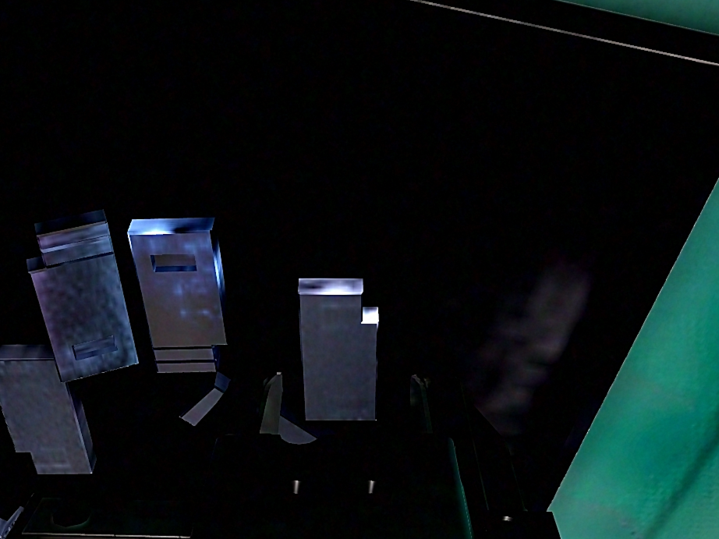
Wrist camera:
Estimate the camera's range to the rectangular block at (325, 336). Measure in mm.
213mm.

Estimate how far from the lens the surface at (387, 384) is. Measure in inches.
9.1in.

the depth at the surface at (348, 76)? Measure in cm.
18.1cm.

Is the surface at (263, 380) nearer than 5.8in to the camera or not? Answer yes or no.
No.

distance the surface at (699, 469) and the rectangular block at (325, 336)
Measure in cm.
12.2cm.

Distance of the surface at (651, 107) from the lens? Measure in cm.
18.6cm.

